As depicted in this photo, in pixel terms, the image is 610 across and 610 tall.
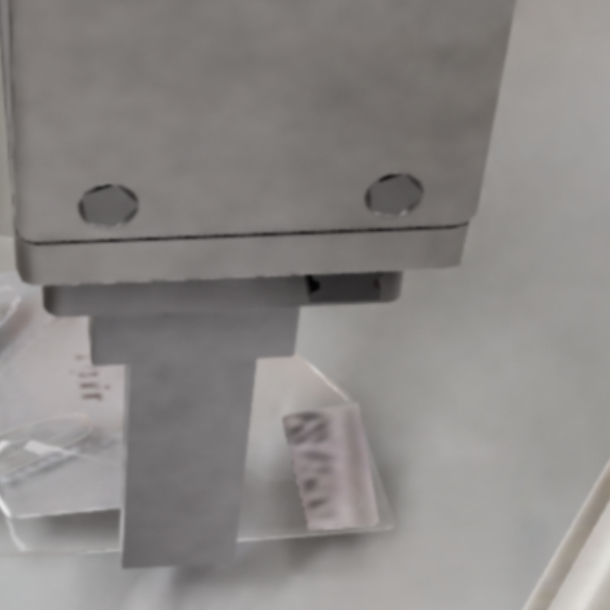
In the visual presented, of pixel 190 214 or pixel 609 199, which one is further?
pixel 609 199

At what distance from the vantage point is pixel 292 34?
7.38 inches

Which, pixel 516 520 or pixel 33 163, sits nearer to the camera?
pixel 33 163

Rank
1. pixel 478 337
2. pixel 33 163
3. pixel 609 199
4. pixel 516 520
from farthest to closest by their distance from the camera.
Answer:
pixel 609 199
pixel 478 337
pixel 516 520
pixel 33 163

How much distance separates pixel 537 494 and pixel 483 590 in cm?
2.2

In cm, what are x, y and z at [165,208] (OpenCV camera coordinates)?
(-1.3, -0.9, 20.0)

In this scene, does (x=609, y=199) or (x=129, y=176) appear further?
(x=609, y=199)

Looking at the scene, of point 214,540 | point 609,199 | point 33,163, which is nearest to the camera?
point 33,163

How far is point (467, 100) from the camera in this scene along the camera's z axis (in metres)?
0.20

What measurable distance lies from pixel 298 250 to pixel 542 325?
0.513 ft

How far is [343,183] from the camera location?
0.659 feet

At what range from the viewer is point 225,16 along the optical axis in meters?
0.18

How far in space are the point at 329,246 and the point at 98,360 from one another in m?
0.06

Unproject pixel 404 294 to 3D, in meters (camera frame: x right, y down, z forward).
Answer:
(0.016, -0.002, 0.360)

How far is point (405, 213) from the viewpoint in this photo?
0.672ft

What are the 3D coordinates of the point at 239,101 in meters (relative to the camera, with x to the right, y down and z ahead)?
(-0.006, -0.018, 0.192)

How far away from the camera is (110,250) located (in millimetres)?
203

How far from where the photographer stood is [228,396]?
0.27m

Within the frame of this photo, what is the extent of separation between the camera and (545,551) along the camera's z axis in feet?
1.05

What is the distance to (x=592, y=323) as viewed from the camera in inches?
14.12

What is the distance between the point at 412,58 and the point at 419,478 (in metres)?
0.15

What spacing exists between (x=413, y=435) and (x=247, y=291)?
118 mm
